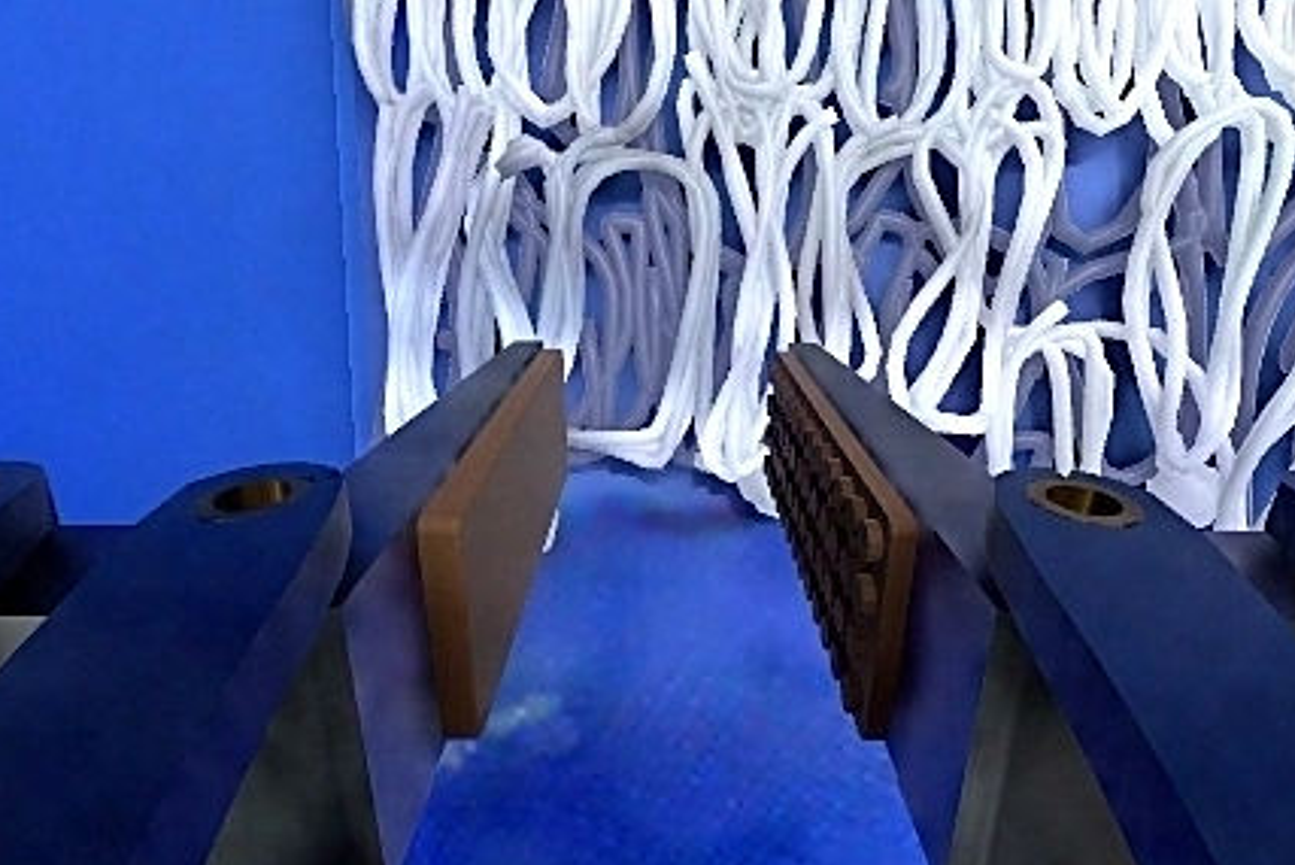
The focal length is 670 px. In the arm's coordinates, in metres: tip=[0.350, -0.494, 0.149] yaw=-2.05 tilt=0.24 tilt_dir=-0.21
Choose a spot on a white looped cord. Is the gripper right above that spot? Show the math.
White looped cord: at (999, 429)
Spot straight below the gripper: (679, 391)
Gap right in the picture ≈ 0.073 m
Gap up in the picture ≈ -0.007 m
Picture right, in the arm's axes = (cos(yaw), sin(yaw)) = (cos(-2.05), sin(-2.05)) = (-0.461, -0.887)
Picture up, in the arm's axes = (-sin(yaw), cos(yaw)) = (0.887, -0.461)
Move = gap right * picture right + gap up * picture up = 0.073 * (-0.461, -0.887) + (-0.007) * (0.887, -0.461) = (-0.040, -0.062) m
Goal = tip + move = (0.350, -0.494) + (-0.040, -0.062) = (0.310, -0.556) m
Length of the move = sqrt((-0.040)^2 + (-0.062)^2) = 0.074 m
Lined up (within 0.02 m)? 0.074 >= 0.02, so no
